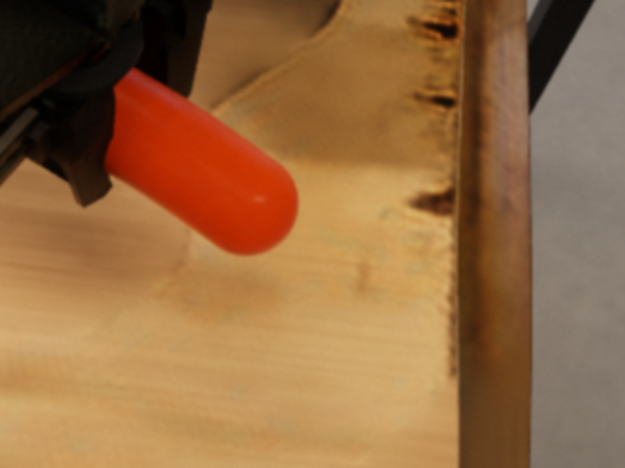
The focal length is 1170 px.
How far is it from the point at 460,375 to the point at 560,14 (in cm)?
75.6

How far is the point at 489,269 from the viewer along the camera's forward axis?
1.233 ft

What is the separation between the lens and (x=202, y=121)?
282mm

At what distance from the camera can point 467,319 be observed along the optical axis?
0.37 m

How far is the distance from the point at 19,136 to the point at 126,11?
0.115ft

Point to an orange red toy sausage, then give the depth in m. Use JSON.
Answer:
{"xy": [219, 167], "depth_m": 0.277}

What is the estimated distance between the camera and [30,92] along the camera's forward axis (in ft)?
0.77

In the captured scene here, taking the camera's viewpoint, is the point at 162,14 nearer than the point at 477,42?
Yes

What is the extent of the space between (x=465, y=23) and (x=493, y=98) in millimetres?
33

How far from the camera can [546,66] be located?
112.0cm

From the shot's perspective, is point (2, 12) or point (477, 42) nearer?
point (2, 12)

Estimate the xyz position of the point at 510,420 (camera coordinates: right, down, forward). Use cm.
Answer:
(6.0, 5.7, 35.3)

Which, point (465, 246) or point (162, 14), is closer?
point (162, 14)

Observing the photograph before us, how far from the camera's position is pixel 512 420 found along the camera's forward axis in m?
0.35

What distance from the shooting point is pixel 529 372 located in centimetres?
36.1

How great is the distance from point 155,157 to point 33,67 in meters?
0.05

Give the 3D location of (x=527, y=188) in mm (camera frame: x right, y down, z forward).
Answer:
(72, -15, 392)

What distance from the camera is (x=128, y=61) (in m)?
0.25
